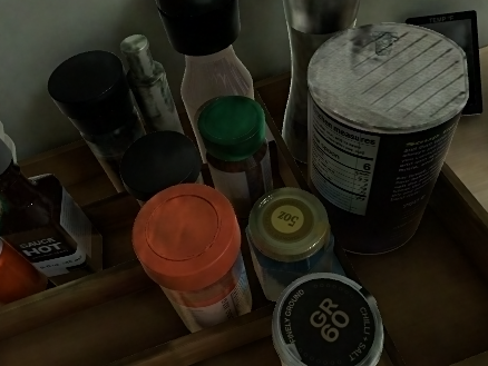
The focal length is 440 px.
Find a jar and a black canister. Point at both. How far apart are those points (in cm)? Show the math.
Jar: pixel (215, 290), depth ≈ 23.7 cm
Black canister: pixel (372, 73), depth ≈ 23.9 cm
Difference in the image plane ≈ 14.5 cm
Depth difference = 23.9 - 23.7 = 0.2 cm
Total distance = √(difference in the image plane² + depth difference²) = √(14.5² + 0.2²) = 14.5 cm
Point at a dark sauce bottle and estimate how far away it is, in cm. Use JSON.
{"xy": [58, 221], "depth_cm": 28.5}
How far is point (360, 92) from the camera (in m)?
0.232
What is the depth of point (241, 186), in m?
0.292
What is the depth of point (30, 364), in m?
0.312
